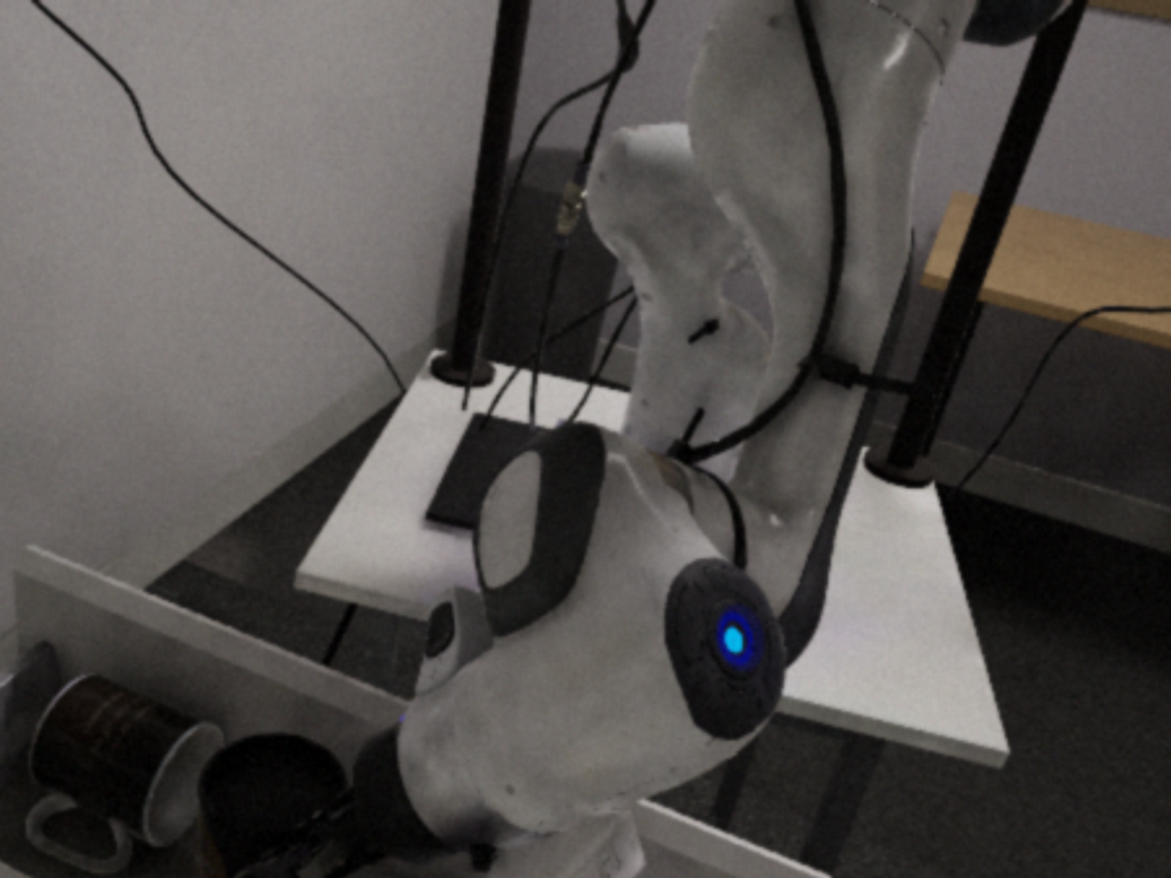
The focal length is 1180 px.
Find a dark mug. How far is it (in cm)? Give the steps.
Location: (89, 726)
Edge pixels: (76, 864), (149, 696)
Size in the image = sqrt((149 - 76)^2 + (864 - 696)^2) = 183 px
Real size: about 11.7 cm
Depth = focal length * real size / size in the image = 1180 * 11.7 / 183 = 75.4 cm
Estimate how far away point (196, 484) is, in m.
2.281
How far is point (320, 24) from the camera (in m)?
2.166
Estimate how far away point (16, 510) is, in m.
1.813
